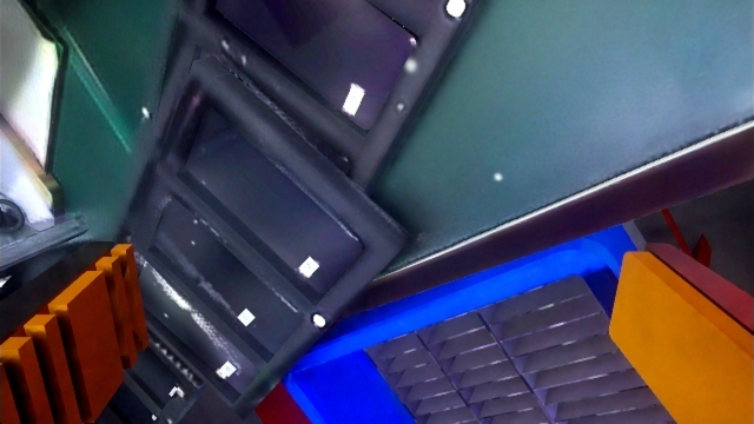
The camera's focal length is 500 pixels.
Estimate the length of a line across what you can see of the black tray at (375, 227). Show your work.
Physical span ≈ 20.6 cm
Edges: (155, 171), (328, 328)
Span in the image = √((328 - 155)² + (328 - 171)²) = 234 px
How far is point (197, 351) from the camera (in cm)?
55.6
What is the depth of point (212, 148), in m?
0.411
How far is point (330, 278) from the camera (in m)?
0.415
